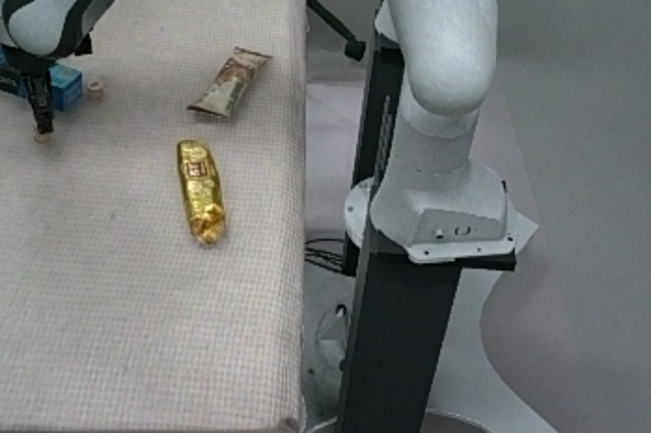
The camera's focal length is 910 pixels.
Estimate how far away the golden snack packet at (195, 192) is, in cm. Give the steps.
Actual span ≈ 5.3 cm
Endpoints: (182, 195), (219, 187)
Span in pixels = √((219 − 182)² + (195 − 187)²) = 38 px
Distance from the camera = focal length × actual span ÷ span in pixels = 910 × 5.3 ÷ 38 = 126.9 cm
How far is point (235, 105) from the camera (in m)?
1.517
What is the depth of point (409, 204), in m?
1.281
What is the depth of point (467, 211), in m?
1.294
